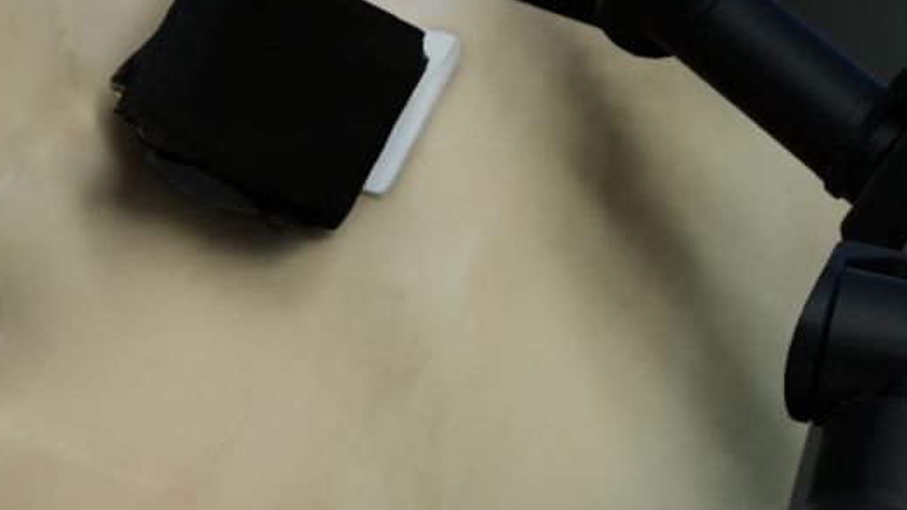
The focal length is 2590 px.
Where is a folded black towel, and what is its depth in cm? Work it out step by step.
Pixel: (225, 85)
Edges: (172, 18), (378, 136)
Apparent size = sqrt((378 - 172)^2 + (136 - 18)^2) = 237 px
Real size ≈ 17.1 cm
Distance = focal length * real size / apparent size = 2590 * 17.1 / 237 = 186.9 cm
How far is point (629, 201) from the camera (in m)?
1.974
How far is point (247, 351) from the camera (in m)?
1.891
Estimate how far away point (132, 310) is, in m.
1.892
